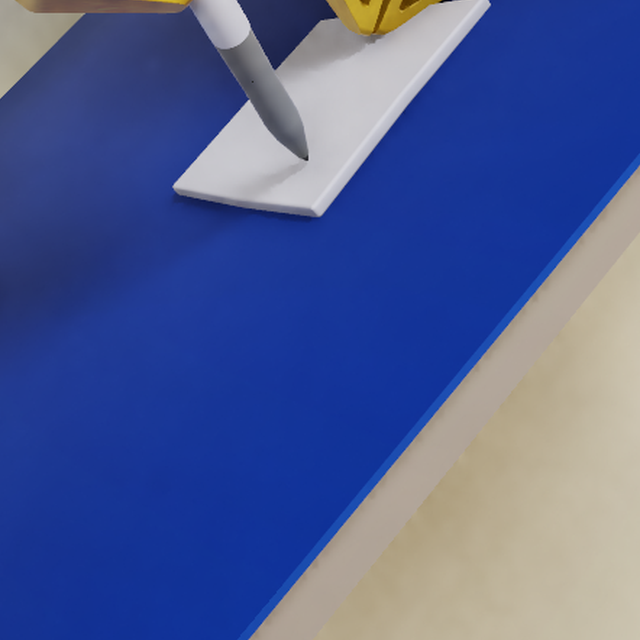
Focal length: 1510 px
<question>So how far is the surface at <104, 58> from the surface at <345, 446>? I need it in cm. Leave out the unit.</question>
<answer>34.2</answer>
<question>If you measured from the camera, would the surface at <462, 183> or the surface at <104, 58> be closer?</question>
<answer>surface at <462, 183></answer>
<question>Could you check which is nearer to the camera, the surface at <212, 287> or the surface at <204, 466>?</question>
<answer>surface at <204, 466></answer>
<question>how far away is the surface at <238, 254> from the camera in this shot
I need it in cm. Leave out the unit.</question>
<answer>40.4</answer>
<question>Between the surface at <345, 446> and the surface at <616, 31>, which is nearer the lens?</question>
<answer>surface at <345, 446></answer>
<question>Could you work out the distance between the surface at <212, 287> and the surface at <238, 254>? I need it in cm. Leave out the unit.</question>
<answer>1.2</answer>
